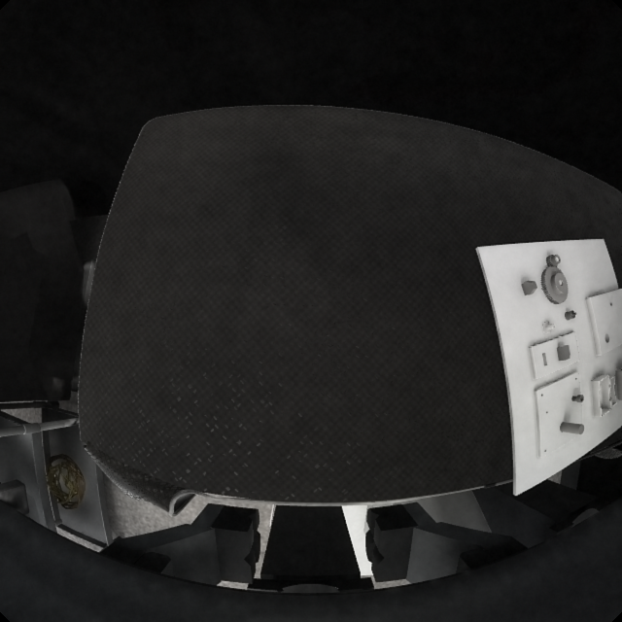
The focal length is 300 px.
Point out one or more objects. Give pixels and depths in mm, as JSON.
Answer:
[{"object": "large grey gear", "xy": [556, 275], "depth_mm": 359}]

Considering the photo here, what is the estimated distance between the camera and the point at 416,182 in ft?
1.352

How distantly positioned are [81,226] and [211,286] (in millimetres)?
1484

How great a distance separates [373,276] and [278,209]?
0.522 feet

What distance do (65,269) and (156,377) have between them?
1051mm

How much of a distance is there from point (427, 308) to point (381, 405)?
0.139 meters

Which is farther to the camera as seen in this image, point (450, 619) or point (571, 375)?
point (571, 375)

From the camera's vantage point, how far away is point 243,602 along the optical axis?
2.4 cm

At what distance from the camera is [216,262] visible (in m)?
0.378

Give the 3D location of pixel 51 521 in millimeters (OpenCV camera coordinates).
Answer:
(-887, 718, 552)

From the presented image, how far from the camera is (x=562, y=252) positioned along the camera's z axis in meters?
0.391

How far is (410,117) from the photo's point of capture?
1.440ft

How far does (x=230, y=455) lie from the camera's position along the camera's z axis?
0.330m

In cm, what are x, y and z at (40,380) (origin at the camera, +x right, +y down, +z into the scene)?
(-102.7, 26.4, 78.1)

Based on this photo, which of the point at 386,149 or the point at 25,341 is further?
the point at 25,341

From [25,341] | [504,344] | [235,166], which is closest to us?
[504,344]

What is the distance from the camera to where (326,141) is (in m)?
0.421

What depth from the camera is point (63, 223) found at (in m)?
0.911
